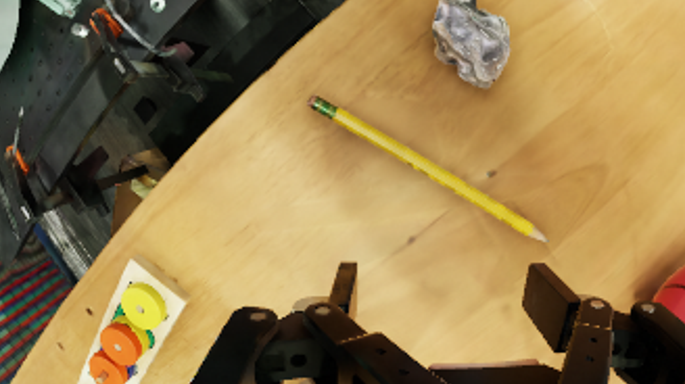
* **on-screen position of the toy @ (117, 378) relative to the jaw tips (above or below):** below
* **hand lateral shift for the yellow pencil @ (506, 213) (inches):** 2 right
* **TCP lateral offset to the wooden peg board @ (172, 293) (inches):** 7 left
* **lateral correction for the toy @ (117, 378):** left
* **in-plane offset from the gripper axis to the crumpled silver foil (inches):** 1 right, 4 up
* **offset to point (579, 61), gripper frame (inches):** 4 right, 4 up, 4 forward
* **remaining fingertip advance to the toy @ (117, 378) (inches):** 2
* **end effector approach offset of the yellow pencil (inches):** 3
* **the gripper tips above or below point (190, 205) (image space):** below
